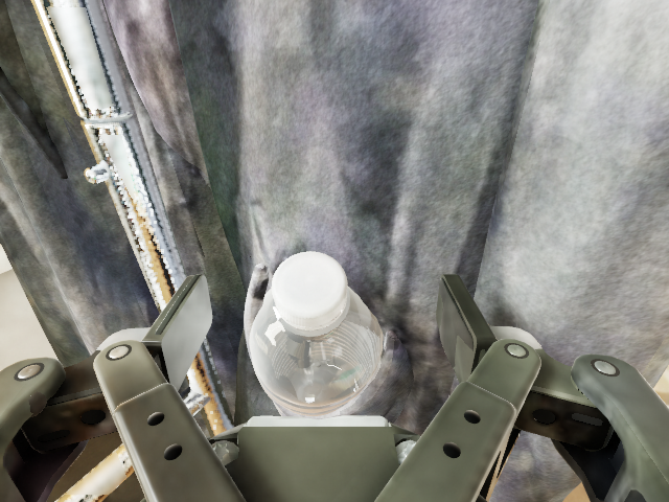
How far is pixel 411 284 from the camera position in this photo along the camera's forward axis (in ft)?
0.514

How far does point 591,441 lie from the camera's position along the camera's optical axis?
3.59 inches

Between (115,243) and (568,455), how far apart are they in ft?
1.265

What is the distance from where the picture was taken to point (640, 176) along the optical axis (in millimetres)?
91

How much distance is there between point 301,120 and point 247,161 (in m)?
0.040

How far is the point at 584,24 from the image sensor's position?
91 mm

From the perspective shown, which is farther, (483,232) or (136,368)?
(483,232)

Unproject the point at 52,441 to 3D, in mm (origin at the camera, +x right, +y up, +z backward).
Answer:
(-69, -47, -91)

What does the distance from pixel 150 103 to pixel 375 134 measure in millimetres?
197

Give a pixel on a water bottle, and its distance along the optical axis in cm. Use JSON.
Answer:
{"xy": [314, 387], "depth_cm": 15.8}

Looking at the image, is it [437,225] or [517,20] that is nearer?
[517,20]

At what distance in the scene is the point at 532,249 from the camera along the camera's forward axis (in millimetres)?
123

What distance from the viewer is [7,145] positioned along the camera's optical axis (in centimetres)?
31.3

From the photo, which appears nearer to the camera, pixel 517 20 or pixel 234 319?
pixel 517 20

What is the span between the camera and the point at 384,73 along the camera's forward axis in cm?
12.0

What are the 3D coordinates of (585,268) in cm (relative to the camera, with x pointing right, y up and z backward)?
(7.3, -0.5, -10.9)

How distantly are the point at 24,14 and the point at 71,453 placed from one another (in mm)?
288

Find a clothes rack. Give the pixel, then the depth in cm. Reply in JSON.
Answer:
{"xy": [109, 107], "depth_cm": 16.6}

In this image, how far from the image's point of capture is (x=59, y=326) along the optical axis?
510 millimetres
